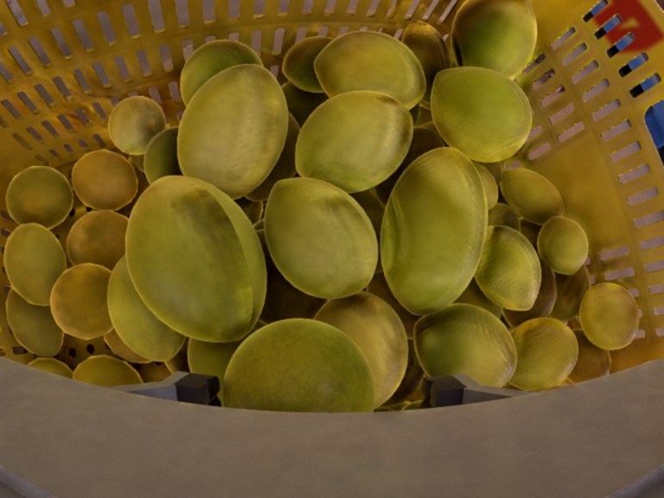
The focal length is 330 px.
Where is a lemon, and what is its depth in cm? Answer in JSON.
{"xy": [314, 218], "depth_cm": 12.6}
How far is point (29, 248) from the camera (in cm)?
14.9
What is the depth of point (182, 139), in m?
0.138
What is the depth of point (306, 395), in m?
0.080
